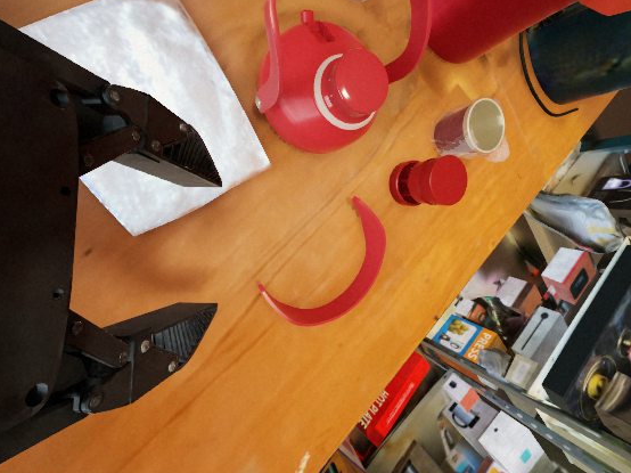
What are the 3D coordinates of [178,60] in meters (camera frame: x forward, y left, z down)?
(0.258, 0.124, -0.161)

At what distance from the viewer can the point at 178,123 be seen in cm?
13.6

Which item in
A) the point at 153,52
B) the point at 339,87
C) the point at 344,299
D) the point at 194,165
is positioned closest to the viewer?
the point at 194,165

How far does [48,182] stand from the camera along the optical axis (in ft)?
0.217

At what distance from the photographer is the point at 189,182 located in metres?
0.173

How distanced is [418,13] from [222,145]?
21.2cm

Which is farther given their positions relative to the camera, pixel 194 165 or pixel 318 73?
pixel 318 73

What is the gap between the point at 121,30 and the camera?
241 mm

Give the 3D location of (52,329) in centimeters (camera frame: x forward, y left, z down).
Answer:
(6.9, 6.1, 2.1)

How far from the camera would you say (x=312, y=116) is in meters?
0.258

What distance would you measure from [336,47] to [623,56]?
407mm

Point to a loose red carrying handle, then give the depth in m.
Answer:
(374,266), 0.349 m

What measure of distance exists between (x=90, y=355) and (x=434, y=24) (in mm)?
437

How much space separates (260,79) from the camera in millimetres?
279

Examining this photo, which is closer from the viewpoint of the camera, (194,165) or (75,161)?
(75,161)

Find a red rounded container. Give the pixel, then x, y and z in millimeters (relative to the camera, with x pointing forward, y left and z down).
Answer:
(287, 66), at (253, 24, -154)

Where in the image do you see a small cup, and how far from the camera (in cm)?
(465, 135), 32.8 cm

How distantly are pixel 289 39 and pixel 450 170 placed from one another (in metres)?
0.211

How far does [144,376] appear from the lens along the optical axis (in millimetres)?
119

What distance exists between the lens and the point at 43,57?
8.1 centimetres
